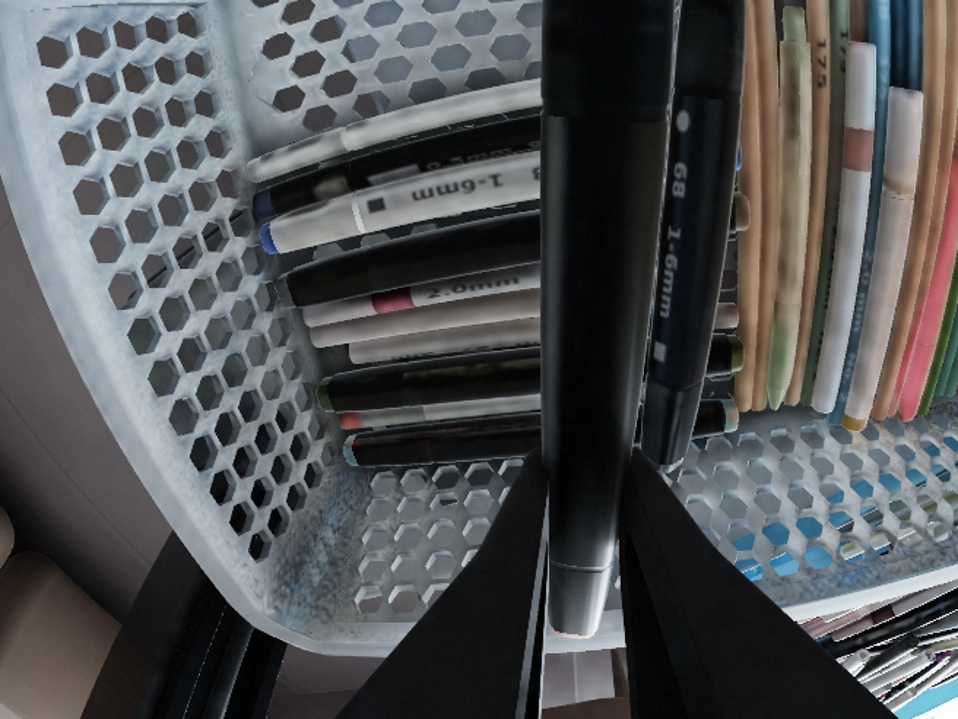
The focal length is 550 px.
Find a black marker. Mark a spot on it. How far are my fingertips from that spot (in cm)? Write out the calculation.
Where the fingertips would meet: pixel (584, 469), depth: about 10.3 cm
Black marker: pixel (614, 190), depth: about 5.7 cm
Ahead = object depth - fingertip depth = 5.7 - 10.3 = -4.6 cm
Right of the fingertips: about 0.1 cm
Down from the fingertips: about -3.4 cm
Distance = sqrt(ahead^2 + right^2 + down^2) = sqrt((-4.6)^2 + 0.1^2 + (-3.4)^2) = 5.7 cm
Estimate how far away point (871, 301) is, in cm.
16.8
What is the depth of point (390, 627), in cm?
17.6
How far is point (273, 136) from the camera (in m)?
0.146
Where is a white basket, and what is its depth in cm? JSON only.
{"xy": [327, 589], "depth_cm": 18.5}
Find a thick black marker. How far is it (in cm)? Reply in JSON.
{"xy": [681, 309], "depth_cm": 15.0}
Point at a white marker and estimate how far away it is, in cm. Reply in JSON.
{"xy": [481, 176], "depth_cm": 14.6}
